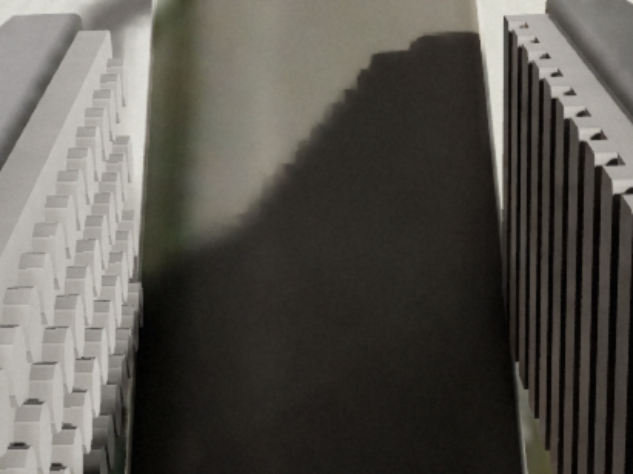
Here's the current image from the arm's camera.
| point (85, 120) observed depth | 9 cm |
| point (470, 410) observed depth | 10 cm |
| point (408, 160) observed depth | 12 cm |
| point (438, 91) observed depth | 12 cm |
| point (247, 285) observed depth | 11 cm |
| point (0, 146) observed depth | 8 cm |
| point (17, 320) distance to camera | 6 cm |
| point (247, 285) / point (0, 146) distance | 4 cm |
